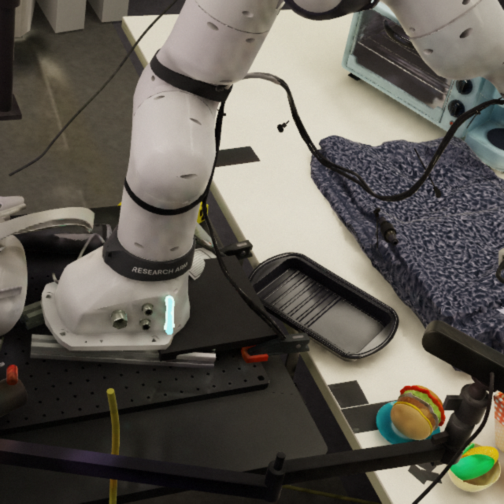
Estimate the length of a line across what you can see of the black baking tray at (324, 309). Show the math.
True size ≈ 25.9 cm
Edge pixels: (256, 266), (386, 345)
Size in the image = √((386 − 256)² + (345 − 266)²) = 152 px
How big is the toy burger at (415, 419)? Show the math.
True size ≈ 7.7 cm
Edge pixels: (407, 437), (430, 389)
Size in the image = √((430 − 407)² + (437 − 389)²) = 53 px
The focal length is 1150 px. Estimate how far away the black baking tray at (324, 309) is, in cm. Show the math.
Distance = focal length × true size / size in the image = 1150 × 25.9 / 152 = 196.0 cm
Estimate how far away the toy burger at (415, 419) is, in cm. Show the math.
Distance = focal length × true size / size in the image = 1150 × 7.7 / 53 = 167.1 cm
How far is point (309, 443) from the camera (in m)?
1.665
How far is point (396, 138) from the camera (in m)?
2.356
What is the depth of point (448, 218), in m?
2.035
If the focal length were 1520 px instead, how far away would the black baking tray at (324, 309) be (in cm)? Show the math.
Distance = focal length × true size / size in the image = 1520 × 25.9 / 152 = 259.0 cm
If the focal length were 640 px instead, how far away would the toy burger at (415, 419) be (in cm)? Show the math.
Distance = focal length × true size / size in the image = 640 × 7.7 / 53 = 93.0 cm
